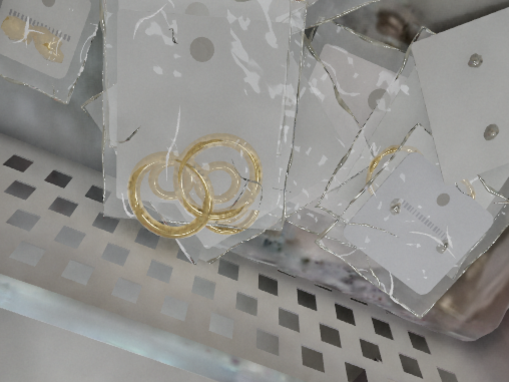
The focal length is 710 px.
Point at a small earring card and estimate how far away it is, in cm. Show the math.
Pixel: (413, 223)
Edge pixels: (369, 281), (455, 182)
Size in pixels = √((455 - 369)² + (281 - 182)²) = 131 px
Physical size ≈ 4.1 cm
Depth = focal length × physical size / size in pixels = 710 × 4.1 / 131 = 22.2 cm
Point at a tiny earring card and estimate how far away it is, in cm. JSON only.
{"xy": [39, 21], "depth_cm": 22.6}
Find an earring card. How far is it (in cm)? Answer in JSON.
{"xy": [355, 166], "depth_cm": 21.6}
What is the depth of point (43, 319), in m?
0.189
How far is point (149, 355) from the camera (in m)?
0.194
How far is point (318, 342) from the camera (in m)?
0.219
